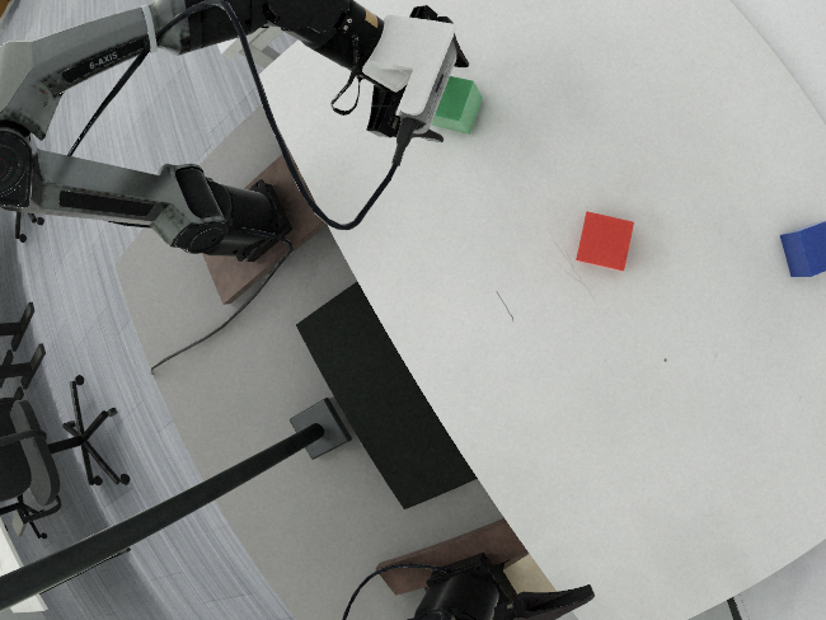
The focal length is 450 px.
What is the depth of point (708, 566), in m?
0.44
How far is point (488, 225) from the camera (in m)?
0.51
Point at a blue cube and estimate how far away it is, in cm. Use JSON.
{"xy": [821, 242], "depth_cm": 37.7}
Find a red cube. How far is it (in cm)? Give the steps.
Pixel: (602, 252)
Endpoints: (599, 266), (610, 216)
Apparent size = √((610 − 599)² + (266 − 216)²) = 51 px
Real size ≈ 5.1 cm
Distance = focal length × real size / apparent size = 450 × 5.1 / 51 = 45.0 cm
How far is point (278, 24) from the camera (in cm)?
28.2
